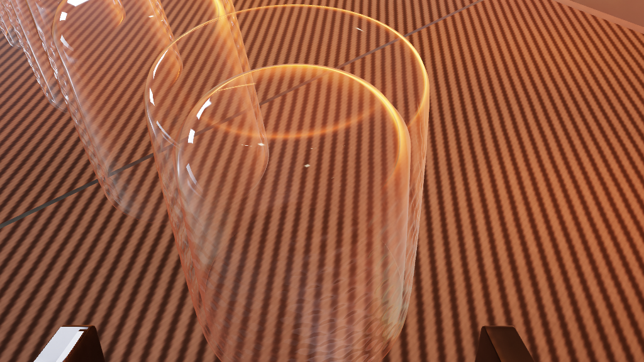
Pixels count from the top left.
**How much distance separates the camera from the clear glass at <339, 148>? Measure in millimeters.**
75 millimetres

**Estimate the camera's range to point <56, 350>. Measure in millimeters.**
87 millimetres

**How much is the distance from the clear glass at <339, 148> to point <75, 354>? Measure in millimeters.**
68 millimetres

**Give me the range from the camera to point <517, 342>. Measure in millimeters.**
90 millimetres

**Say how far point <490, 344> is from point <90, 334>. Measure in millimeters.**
85 millimetres

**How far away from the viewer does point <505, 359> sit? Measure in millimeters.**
86 millimetres

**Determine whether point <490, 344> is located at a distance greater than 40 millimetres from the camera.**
Yep

